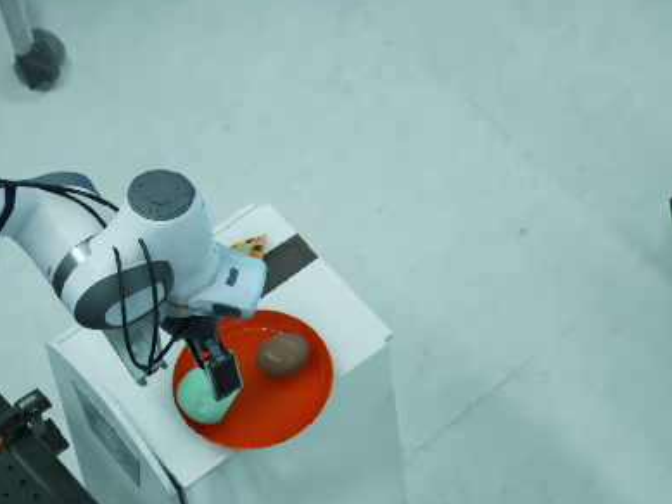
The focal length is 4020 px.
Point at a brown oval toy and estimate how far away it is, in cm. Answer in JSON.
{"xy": [289, 347], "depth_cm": 448.5}
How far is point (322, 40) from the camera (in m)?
5.750
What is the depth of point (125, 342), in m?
4.120
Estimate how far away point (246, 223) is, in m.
4.625
